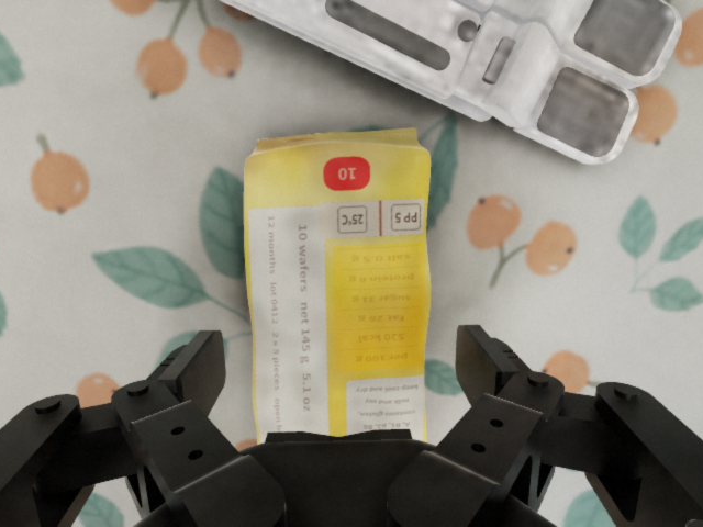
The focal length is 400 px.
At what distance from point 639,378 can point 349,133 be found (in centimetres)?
17.6

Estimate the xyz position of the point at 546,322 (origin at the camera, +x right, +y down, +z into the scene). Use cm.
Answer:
(8.8, 2.7, 18.3)

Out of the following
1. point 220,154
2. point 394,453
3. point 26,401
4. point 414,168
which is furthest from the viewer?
point 26,401

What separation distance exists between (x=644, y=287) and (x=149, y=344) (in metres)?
0.224

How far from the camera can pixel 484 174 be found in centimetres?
16.7

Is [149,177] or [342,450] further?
[149,177]

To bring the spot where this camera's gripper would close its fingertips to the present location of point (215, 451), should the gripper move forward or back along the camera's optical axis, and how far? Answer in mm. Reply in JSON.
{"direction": "back", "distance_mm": 82}

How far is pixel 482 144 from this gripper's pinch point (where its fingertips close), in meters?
0.099

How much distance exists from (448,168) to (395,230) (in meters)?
0.042

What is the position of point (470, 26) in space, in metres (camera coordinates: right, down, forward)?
(0.041, -0.081, 0.138)

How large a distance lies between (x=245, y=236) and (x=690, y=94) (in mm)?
185

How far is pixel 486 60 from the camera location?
0.462ft

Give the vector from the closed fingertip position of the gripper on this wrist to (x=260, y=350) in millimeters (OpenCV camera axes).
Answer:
(-31, 3, 3)

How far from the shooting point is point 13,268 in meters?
0.171

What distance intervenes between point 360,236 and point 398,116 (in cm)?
5.4

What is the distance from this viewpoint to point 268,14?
0.138 m

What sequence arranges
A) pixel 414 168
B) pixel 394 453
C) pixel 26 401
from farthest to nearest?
pixel 26 401 → pixel 414 168 → pixel 394 453

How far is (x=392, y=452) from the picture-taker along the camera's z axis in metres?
0.079

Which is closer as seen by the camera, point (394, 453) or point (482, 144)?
point (394, 453)

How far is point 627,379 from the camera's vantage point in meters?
0.190

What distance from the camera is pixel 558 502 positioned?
205 millimetres

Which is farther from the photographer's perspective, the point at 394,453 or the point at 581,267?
the point at 581,267

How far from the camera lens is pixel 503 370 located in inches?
4.33

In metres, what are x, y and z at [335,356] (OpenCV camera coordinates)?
(-0.006, 0.036, 0.155)

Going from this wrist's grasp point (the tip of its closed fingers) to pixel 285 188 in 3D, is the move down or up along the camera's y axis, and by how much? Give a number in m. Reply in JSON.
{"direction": "up", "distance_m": 0.058}

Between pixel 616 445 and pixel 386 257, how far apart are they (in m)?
0.085

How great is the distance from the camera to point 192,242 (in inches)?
6.72
